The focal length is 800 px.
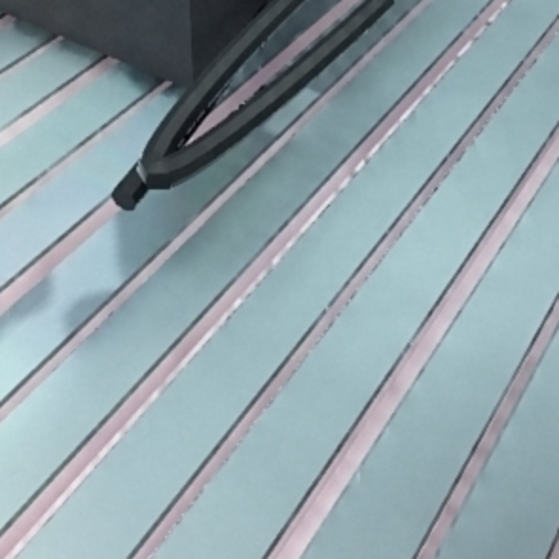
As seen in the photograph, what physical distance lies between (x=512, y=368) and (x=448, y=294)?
0.078 feet

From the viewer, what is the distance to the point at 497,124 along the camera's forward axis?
217 mm

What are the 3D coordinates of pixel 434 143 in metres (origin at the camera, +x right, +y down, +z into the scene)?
(0.041, -0.036, 0.211)

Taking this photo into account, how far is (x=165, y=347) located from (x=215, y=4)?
0.300ft

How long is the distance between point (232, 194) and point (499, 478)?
0.305ft

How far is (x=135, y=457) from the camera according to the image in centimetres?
15.1

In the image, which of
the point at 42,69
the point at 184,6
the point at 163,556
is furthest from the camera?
the point at 42,69

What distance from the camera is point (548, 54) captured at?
23.9cm

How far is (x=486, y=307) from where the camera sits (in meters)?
0.177

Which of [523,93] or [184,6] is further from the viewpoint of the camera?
[523,93]

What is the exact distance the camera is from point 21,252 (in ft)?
0.592

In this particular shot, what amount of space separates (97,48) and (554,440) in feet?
0.506

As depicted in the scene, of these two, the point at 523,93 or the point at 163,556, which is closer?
the point at 163,556

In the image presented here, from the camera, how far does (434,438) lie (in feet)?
0.512

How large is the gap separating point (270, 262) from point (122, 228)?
0.036 m

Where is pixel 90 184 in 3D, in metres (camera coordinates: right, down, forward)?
(-0.047, -0.023, 0.195)

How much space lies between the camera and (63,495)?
0.154 meters

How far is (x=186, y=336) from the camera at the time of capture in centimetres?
17.0

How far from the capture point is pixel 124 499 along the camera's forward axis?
0.145 metres

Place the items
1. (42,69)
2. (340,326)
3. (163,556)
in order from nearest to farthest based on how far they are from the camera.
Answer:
(163,556) → (340,326) → (42,69)

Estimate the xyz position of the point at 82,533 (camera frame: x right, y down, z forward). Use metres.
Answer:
(-0.034, 0.044, 0.141)

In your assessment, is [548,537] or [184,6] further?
[184,6]

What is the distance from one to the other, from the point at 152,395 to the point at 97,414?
0.050 ft
